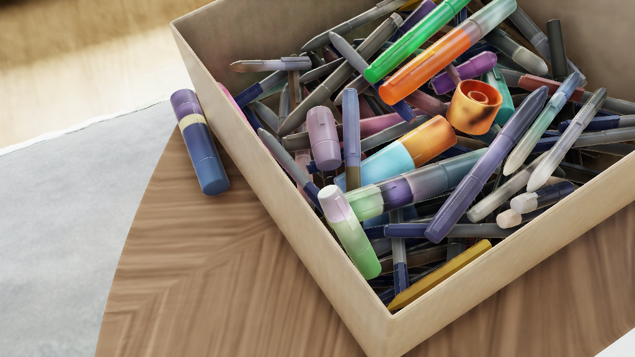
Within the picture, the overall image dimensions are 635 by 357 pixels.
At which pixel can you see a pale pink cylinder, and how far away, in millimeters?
(317, 116), 328 millimeters

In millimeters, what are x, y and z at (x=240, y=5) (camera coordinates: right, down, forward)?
(-44, -100, 336)

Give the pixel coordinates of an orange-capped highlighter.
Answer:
(409, 76)

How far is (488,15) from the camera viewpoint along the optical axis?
13.89 inches

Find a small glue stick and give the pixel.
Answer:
(217,182)

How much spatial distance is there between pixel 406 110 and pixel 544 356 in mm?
158

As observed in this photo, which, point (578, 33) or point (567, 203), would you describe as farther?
point (578, 33)

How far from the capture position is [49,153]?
1.025 metres

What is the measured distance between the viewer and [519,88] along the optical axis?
0.386 meters

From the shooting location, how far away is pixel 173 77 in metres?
1.649

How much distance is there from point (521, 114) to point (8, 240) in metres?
0.851

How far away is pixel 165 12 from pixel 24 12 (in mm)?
436

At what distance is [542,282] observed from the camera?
0.347 metres

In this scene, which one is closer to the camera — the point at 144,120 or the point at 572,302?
the point at 572,302

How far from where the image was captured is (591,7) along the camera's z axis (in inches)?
14.35

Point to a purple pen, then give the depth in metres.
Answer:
(484, 168), 0.308 metres

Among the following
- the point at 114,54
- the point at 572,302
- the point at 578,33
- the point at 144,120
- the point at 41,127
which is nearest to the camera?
the point at 572,302

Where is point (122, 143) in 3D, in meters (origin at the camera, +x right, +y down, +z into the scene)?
(-0.334, -0.060, 1.000)

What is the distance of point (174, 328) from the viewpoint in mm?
339

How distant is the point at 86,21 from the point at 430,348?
1718mm

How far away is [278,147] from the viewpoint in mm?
335
